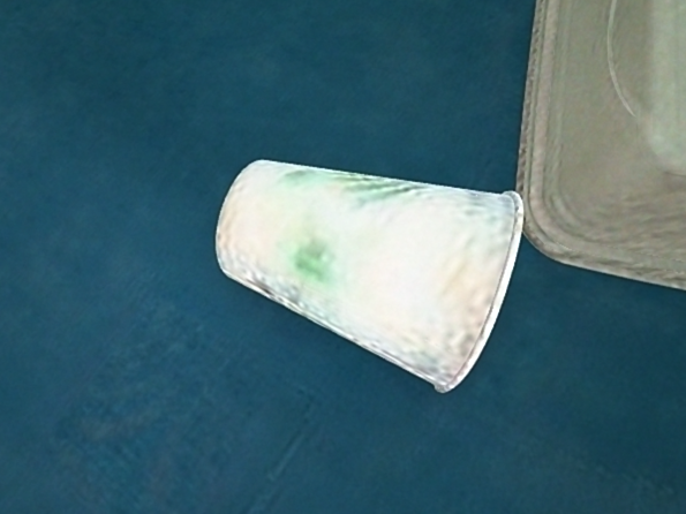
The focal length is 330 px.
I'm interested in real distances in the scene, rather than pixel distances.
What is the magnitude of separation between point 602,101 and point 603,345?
103mm

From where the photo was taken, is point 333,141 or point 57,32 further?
point 57,32

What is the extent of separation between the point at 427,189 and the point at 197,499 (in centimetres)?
15.6

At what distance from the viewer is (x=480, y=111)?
0.592ft

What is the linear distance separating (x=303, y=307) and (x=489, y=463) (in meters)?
0.104

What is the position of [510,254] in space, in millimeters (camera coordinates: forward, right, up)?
(87, 43, 1)

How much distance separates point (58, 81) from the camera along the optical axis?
0.632ft

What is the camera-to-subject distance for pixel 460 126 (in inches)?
7.03

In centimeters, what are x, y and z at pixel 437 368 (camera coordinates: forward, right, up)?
(9.9, 2.8, -3.3)

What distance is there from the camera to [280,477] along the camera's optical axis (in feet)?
0.452

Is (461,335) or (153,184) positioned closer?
(461,335)

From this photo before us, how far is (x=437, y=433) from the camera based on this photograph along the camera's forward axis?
0.141 meters

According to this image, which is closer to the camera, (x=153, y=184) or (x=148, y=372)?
(x=148, y=372)

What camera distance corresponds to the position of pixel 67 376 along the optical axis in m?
0.149

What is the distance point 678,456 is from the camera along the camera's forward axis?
13.8 cm

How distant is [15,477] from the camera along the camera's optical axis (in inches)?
5.47

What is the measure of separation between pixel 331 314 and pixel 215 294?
0.077 m
